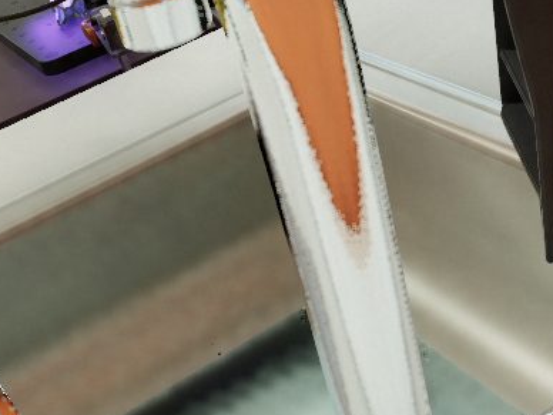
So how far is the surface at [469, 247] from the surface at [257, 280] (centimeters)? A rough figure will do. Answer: 14
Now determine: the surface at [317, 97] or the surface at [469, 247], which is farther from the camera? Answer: surface at [469, 247]
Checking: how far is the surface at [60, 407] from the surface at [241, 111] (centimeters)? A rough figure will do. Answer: 21
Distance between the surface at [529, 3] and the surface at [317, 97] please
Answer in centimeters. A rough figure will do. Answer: 16
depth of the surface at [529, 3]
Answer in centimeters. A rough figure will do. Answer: 27
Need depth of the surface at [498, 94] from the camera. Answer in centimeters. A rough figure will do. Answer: 52
